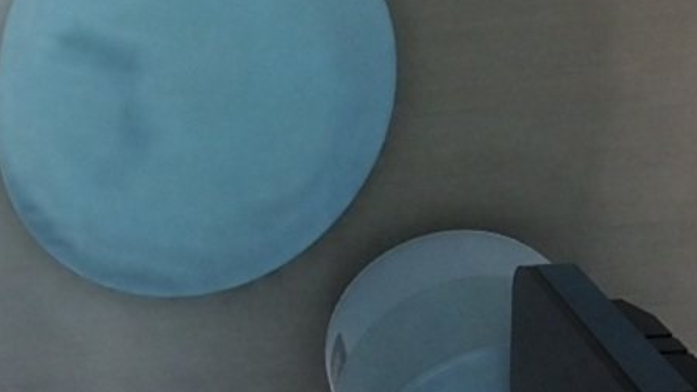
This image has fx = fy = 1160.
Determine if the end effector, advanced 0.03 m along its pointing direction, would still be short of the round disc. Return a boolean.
true
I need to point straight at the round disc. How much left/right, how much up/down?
right 0.012 m, then up 0.012 m
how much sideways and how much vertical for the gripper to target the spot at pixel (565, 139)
right 0.074 m, then up 0.007 m
